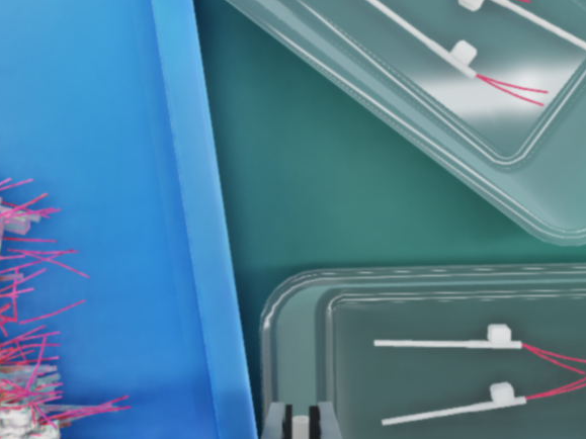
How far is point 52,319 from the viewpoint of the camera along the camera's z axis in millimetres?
274

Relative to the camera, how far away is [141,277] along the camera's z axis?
0.272 m

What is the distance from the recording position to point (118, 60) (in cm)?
26.3

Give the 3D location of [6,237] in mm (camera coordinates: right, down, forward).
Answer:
(-121, 7, 271)

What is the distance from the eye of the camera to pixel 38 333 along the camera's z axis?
0.903 ft

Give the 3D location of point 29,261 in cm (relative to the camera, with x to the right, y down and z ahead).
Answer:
(-11.1, 1.8, 27.2)

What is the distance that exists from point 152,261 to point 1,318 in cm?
6.1

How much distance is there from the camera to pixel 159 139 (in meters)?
0.266

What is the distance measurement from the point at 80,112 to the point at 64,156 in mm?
19

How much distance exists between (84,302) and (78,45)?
0.107 meters

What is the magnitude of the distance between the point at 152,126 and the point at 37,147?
0.159 ft

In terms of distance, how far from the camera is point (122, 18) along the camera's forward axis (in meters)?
0.261

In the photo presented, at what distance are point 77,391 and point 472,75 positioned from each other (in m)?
0.212

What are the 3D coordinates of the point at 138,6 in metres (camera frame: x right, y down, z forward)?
(-0.063, -0.086, 0.260)

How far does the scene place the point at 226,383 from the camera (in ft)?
0.787

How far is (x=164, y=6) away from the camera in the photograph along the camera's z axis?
227 millimetres

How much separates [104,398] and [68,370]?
0.020 metres

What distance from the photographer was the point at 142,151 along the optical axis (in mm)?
266
